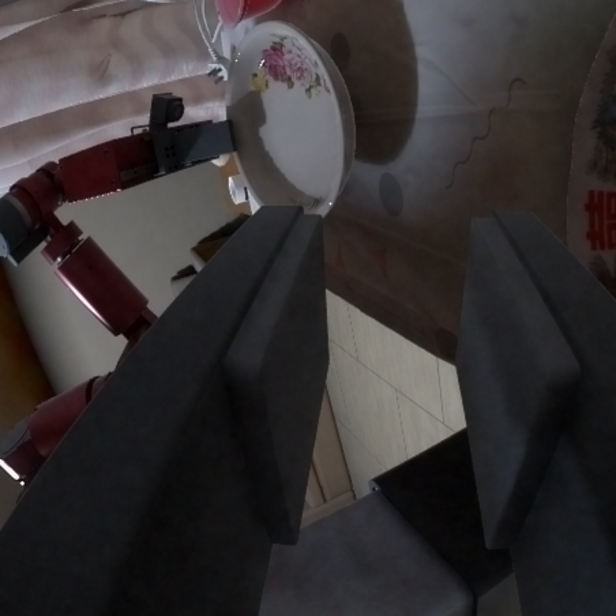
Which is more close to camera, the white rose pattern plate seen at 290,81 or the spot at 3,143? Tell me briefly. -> Going with the white rose pattern plate seen at 290,81.
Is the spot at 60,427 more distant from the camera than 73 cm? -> No.
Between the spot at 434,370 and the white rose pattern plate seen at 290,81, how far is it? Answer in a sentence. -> I get 164.1 cm.
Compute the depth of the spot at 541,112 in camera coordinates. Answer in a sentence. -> The camera is 16.5 cm from the spot at 541,112.
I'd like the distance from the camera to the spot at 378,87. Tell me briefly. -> 27.6 cm or so.
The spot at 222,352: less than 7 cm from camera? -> Yes.
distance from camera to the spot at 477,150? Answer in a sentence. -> It's 21.2 cm away.
